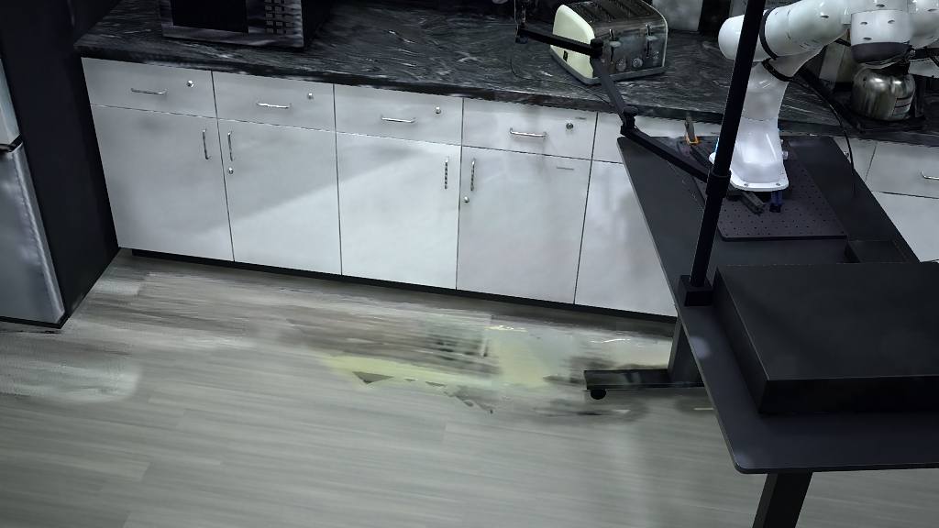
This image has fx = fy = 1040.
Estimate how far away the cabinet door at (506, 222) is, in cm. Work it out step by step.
Actual size ≈ 39.5 cm
Edges: (459, 217), (582, 231)
Size in the image = sqrt((582 - 459)^2 + (231 - 217)^2) = 124 px
Depth = focal length * actual size / size in the image = 1040 * 39.5 / 124 = 331.3 cm
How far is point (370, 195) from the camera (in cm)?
334.5
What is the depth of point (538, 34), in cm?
249.0
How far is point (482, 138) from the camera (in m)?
3.160
